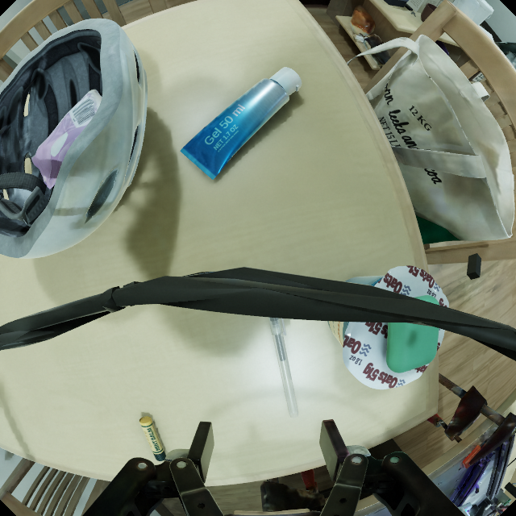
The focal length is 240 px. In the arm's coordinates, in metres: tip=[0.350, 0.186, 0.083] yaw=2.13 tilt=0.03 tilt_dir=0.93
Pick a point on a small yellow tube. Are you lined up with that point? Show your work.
Small yellow tube: pixel (151, 439)
Spot straight below the gripper: (262, 365)
Error right in the image ≈ -0.133 m
Error up in the image ≈ -0.108 m
Image right, in the arm's axes = (cos(yaw), sin(yaw)) = (cos(2.13), sin(2.13)) = (-0.531, 0.848)
Image up, in the arm's axes = (-sin(yaw), cos(yaw)) = (-0.848, -0.531)
Move = error right × image right + error up × image up = -0.133 × (-0.531, 0.848) + (-0.108) × (-0.848, -0.531) = (0.162, -0.055) m
Goal = tip + move = (0.350, 0.186) + (0.162, -0.055) = (0.512, 0.131) m
Length of the move = √(0.162² + (-0.055)²) = 0.171 m
Lined up (within 0.02 m)? 0.171 ≥ 0.02, so no
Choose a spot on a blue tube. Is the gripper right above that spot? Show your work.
Blue tube: pixel (222, 145)
Spot straight below the gripper: (262, 365)
Error right in the image ≈ -0.041 m
Error up in the image ≈ 0.223 m
Image right, in the arm's axes = (cos(yaw), sin(yaw)) = (cos(2.13), sin(2.13)) = (-0.531, 0.848)
Image up, in the arm's axes = (-sin(yaw), cos(yaw)) = (-0.848, -0.531)
Move = error right × image right + error up × image up = -0.041 × (-0.531, 0.848) + 0.223 × (-0.848, -0.531) = (-0.167, -0.153) m
Goal = tip + move = (0.350, 0.186) + (-0.167, -0.153) = (0.183, 0.033) m
Length of the move = √((-0.167)² + (-0.153)²) = 0.226 m
Lined up (within 0.02 m)? 0.226 ≥ 0.02, so no
